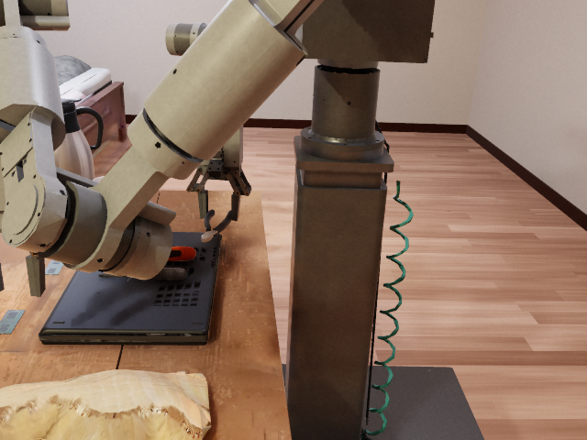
Tell me the distance between the camera and the spot at (402, 402). (in cm) Number only.

136.8

What distance separates the green ram module at (10, 320) from the camera? (in cm) Number only.

97.7

I'd like the distance from the camera to the spot at (260, 404). (in cm) Number only.

81.9

Distance, the spot at (145, 218) to the green ram module at (10, 320)? (in cm) Number only.

53.7

Between the spot at (63, 215) and the spot at (351, 265), how much farther out is the latter? (in cm) Number only.

48.8

The spot at (241, 184) is how far from the camera? (in cm) Number only.

122.3

